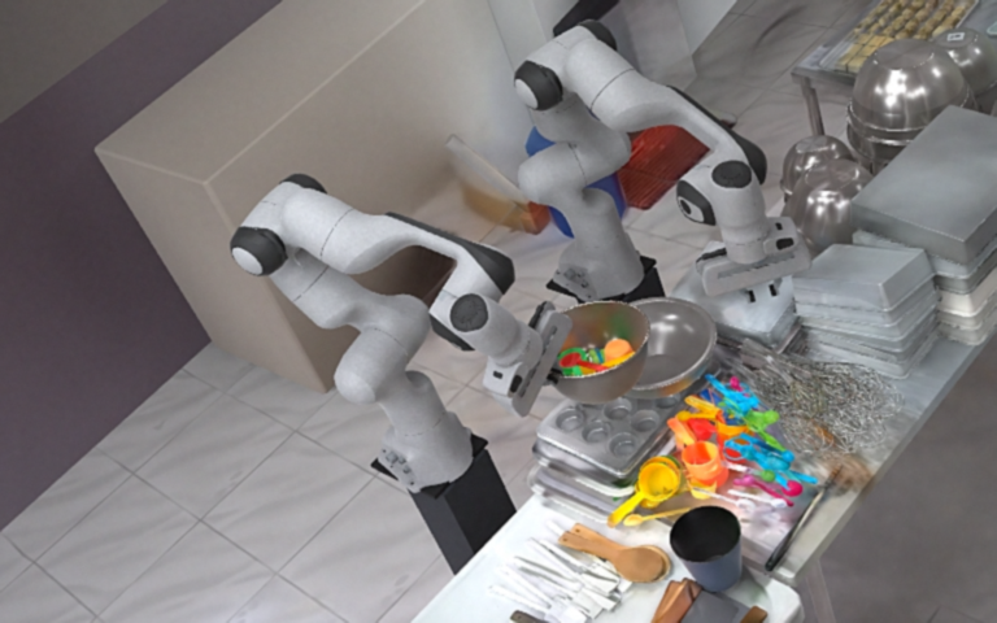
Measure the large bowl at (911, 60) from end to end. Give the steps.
Physical size ≈ 21.7 cm
Edges: (856, 75), (961, 75)
Size in the image = 961 − 856 = 105 px
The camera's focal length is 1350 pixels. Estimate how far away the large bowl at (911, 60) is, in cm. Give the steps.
Distance from the camera = focal length × physical size ÷ size in the image = 1350 × 21.7 ÷ 105 = 279.0 cm
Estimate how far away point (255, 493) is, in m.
4.100
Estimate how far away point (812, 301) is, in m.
2.627
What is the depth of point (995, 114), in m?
2.809
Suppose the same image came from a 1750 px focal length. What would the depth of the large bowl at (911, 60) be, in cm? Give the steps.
Distance from the camera = focal length × physical size ÷ size in the image = 1750 × 21.7 ÷ 105 = 361.7 cm
